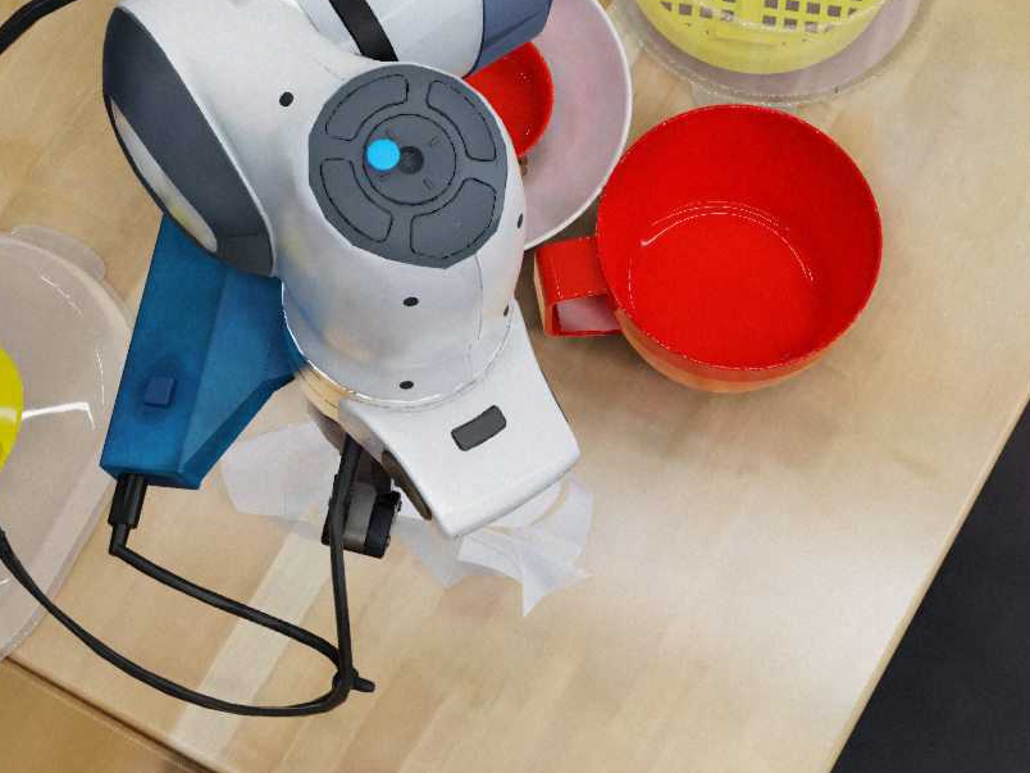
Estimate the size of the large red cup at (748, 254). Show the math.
Real size: about 13.7 cm
Endpoints: (600, 200), (869, 298)
Size in pixels = sqrt((869 - 600)^2 + (298 - 200)^2) = 286 px
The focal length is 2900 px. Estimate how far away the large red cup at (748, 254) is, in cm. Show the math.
Distance from the camera = focal length * real size / size in pixels = 2900 * 13.7 / 286 = 138.9 cm
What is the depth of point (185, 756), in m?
1.381
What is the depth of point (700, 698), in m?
1.388
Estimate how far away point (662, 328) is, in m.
1.440
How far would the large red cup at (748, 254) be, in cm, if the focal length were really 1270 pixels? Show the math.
Distance from the camera = focal length * real size / size in pixels = 1270 * 13.7 / 286 = 60.8 cm
